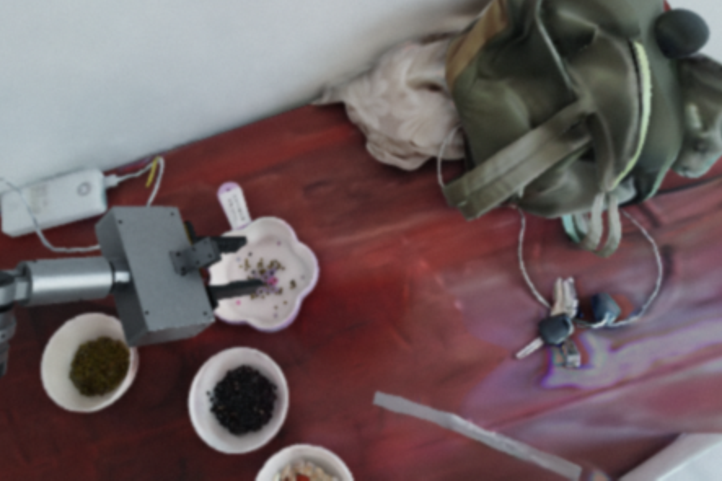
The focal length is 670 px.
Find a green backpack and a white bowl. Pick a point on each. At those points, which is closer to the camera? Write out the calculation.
Green backpack: at (621, 90), depth ≈ 74.5 cm
White bowl: at (217, 424), depth ≈ 82.5 cm
Comparison: 74.5 < 82.5
Closer: green backpack
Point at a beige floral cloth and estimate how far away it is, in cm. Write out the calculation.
Position in the image: (418, 126)
Opposite edges: (384, 55), (410, 169)
Size in the image = √((410 - 384)² + (169 - 55)²) = 117 px
Actual size ≈ 16.1 cm
Distance from the camera = focal length · actual size / size in the image = 670 · 16.1 / 117 = 92.2 cm
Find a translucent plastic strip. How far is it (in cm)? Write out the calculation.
Position in the image: (525, 454)
Opposite edges: (374, 394), (580, 473)
Size in the image = √((580 - 374)² + (473 - 394)²) = 221 px
Actual size ≈ 24.8 cm
Distance from the camera = focal length · actual size / size in the image = 670 · 24.8 / 221 = 75.2 cm
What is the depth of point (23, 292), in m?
0.60
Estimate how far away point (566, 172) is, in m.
0.79
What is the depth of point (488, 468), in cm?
78.2
